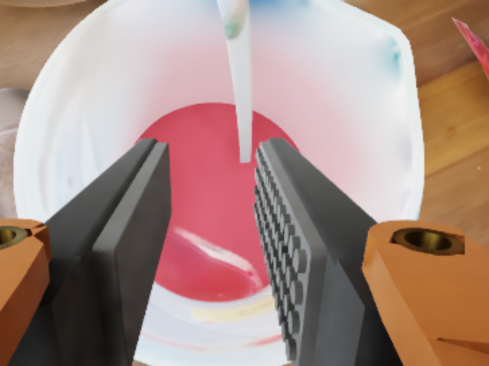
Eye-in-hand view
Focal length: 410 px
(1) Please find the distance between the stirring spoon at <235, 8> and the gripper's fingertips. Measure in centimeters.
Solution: 5.0
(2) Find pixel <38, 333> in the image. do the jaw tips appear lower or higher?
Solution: higher
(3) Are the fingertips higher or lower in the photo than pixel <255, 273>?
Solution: higher
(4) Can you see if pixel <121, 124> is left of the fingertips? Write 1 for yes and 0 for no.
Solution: 1
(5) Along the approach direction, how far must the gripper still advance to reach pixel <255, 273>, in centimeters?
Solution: 6.2
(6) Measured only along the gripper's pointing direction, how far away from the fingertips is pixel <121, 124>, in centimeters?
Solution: 6.6
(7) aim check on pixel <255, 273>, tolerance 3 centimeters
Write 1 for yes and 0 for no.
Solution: 0
